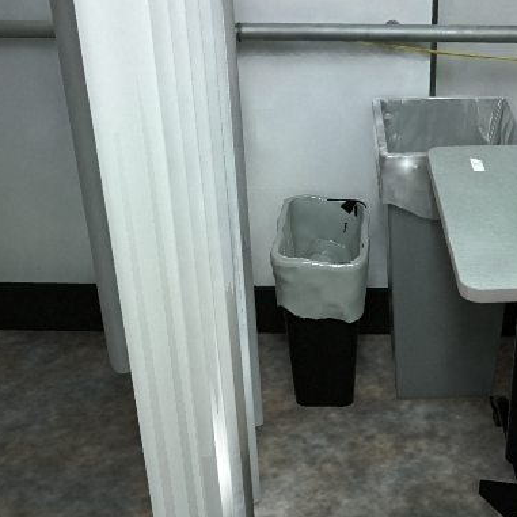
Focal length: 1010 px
1. What depth does the camera see the black waste bin at (x=333, y=263) at?
The camera is 7.9 feet from the black waste bin at (x=333, y=263).
2. Is the black waste bin at (x=333, y=263) more than 1.4 feet wide, edge to edge?
no
3. What length does the black waste bin at (x=333, y=263) have?
1.8 feet.
